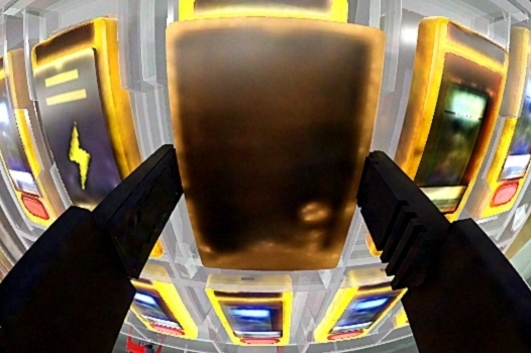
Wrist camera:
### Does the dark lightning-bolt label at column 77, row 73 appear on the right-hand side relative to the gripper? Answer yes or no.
no

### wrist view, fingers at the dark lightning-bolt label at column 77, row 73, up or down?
up

